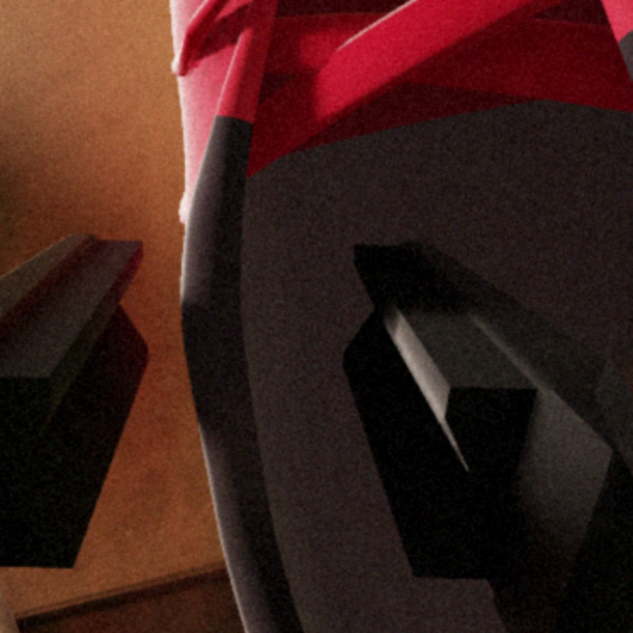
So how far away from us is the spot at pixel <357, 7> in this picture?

About 0.076 m

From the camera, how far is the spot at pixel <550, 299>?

About 0.141 m

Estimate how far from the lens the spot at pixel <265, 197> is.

About 0.138 m

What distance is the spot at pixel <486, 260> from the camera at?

About 0.144 m

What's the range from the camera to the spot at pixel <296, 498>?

About 0.135 m

